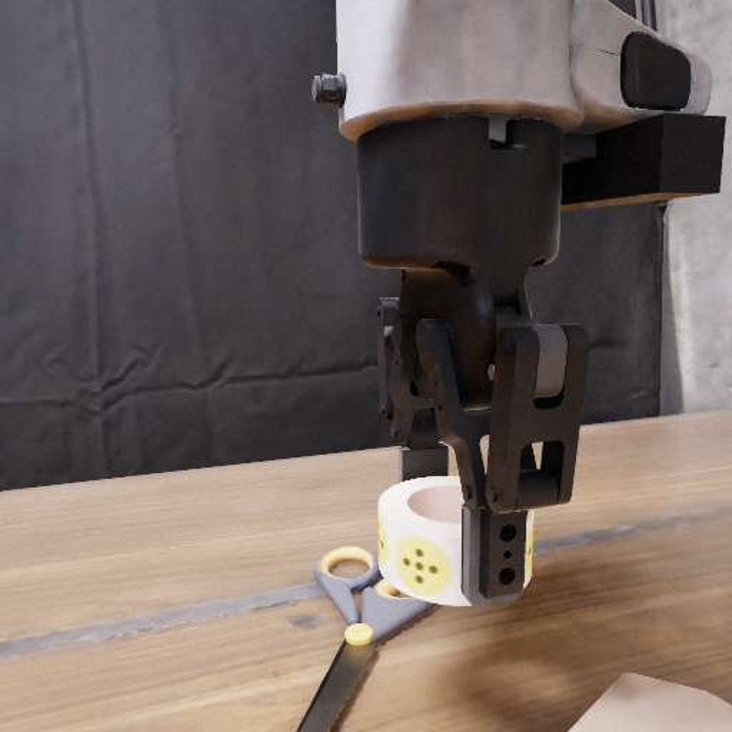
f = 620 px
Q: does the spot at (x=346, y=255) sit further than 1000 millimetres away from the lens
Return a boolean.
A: false
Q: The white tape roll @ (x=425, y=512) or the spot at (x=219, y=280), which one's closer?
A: the white tape roll @ (x=425, y=512)
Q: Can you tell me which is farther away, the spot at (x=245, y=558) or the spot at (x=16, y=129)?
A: the spot at (x=16, y=129)
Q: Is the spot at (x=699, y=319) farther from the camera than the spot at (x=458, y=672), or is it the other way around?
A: the spot at (x=699, y=319)
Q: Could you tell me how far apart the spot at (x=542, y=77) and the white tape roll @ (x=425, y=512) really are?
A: 177 millimetres
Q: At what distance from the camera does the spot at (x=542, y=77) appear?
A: 191 millimetres
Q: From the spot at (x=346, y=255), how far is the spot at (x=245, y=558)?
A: 432 millimetres
